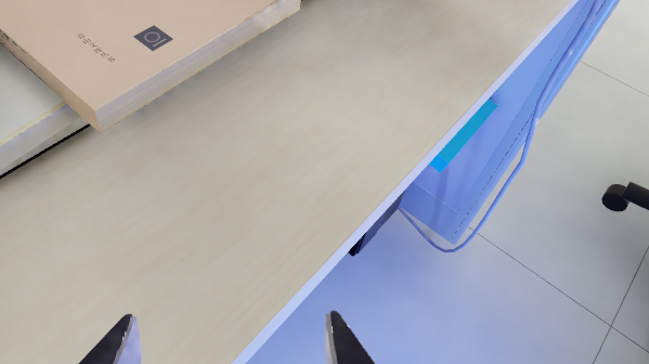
Operator: In the left-right direction, how far is the point at x=386, y=177 from the fingers? Measure in inches. Answer in JSON. Use signs: + is right.
Robot: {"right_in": 3.4}
Operator: How close are the fingertips to the point at x=450, y=47, distance-wise? Measure in inches. Answer in JSON.
Robot: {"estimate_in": 15.2}
Operator: How long is a straight line from the fingertips to the point at x=255, y=22? Measure in inches. Answer in JSON.
Robot: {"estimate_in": 9.8}
Operator: How far must you still advance to be level with the point at x=386, y=177? Measure in inches. Answer in JSON.
Robot: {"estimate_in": 8.7}
